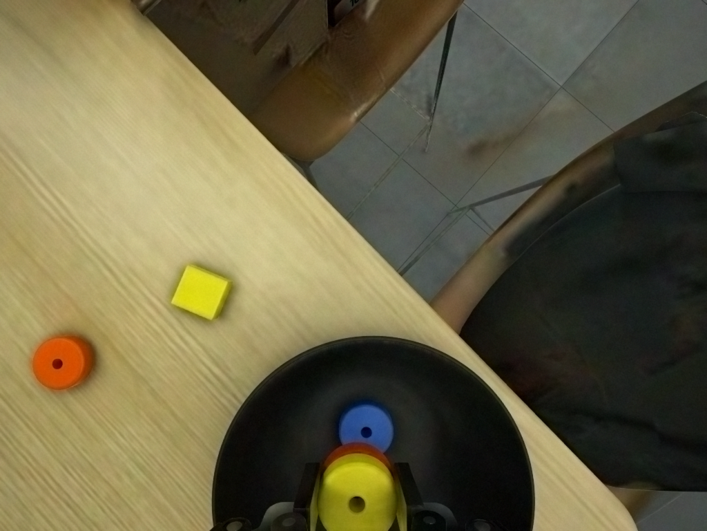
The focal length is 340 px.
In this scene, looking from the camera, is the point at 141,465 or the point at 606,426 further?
the point at 606,426

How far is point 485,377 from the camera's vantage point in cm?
24.8

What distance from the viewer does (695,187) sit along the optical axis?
324 millimetres

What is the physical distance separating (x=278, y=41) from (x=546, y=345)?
1.687 ft

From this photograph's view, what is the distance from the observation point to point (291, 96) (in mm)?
516

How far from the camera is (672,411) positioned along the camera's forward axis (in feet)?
1.275

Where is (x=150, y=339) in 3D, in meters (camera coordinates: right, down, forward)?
(-0.149, 0.054, 0.251)

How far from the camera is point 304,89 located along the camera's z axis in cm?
51.6

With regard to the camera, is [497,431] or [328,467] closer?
[328,467]

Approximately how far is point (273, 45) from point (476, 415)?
0.477 m

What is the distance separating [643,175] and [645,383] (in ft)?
0.761

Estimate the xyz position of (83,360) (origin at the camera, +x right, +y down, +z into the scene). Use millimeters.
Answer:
(-189, 66, 240)

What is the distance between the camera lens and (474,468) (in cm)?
22.5

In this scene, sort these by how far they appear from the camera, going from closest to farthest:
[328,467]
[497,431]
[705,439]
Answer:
[328,467]
[497,431]
[705,439]

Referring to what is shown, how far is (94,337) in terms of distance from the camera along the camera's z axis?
0.251 meters

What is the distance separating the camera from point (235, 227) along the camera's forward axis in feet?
0.831

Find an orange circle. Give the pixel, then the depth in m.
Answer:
(64, 373), 0.239 m

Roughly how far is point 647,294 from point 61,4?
575mm

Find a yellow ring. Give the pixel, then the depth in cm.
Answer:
(378,498), 15.5 cm

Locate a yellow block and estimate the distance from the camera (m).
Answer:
(208, 303), 0.240 m
